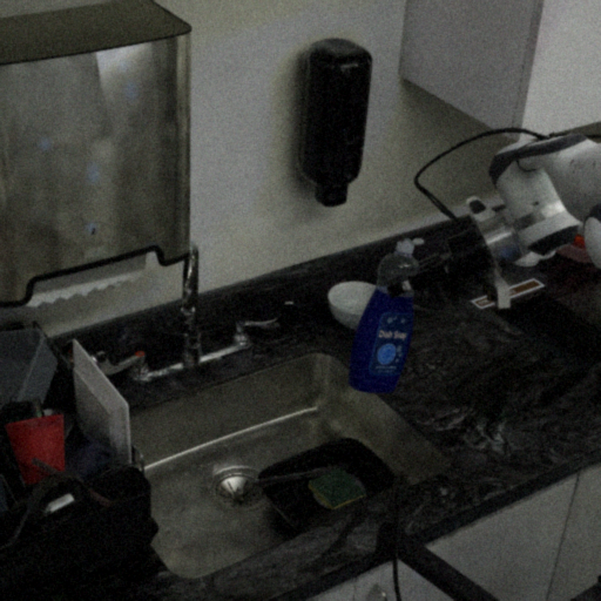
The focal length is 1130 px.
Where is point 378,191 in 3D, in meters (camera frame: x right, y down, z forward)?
(0.153, -0.213, 2.220)

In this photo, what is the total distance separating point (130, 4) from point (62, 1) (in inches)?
3.98

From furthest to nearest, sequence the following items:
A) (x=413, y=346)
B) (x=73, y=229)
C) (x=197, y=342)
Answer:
1. (x=413, y=346)
2. (x=197, y=342)
3. (x=73, y=229)

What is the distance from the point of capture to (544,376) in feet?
6.906

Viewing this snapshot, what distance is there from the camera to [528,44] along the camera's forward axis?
1.794 metres

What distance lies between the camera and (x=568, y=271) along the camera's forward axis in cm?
242.9

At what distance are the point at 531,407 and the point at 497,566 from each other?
28.5cm

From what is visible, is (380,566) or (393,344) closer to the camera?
(380,566)

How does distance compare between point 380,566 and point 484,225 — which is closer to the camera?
point 380,566

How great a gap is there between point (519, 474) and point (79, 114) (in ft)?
3.017

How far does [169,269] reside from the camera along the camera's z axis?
6.623ft

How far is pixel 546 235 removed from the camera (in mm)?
1760

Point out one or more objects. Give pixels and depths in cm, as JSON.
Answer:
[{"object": "liquid soap", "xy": [379, 324], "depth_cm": 190.2}]

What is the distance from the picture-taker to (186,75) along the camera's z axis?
1.597 meters

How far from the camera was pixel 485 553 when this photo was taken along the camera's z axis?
1919 millimetres

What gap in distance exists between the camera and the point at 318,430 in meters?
2.159

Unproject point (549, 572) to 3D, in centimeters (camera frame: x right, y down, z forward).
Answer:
(46.1, 50.2, 209.0)

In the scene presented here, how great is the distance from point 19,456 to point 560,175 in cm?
84.0
